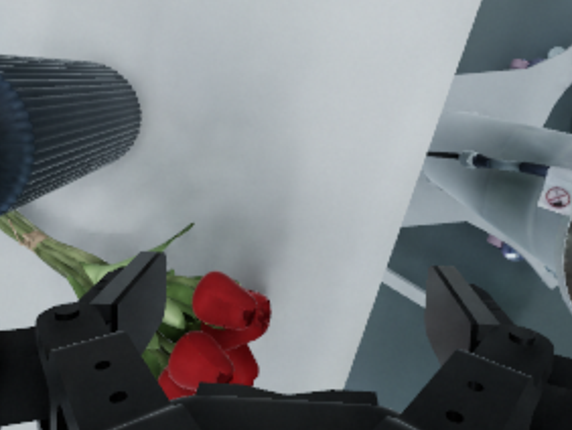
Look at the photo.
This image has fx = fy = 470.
Operator: What's the range from the camera to the point at [185, 183]?
Robot: Approx. 43.9 cm.
Operator: Any idea how far the point at [272, 380] is from the dark ribbed vase located at [41, 112]?
Robot: Approx. 34.3 cm.
Operator: the depth at the dark ribbed vase located at [41, 112]?
Robot: Approx. 25.3 cm.
Operator: delta depth the point at [313, 114] vs the point at [33, 187]?
Robot: Approx. 15.5 cm.
Operator: Depth of the point at [550, 327] from the viewer?
Robot: Approx. 131.8 cm.
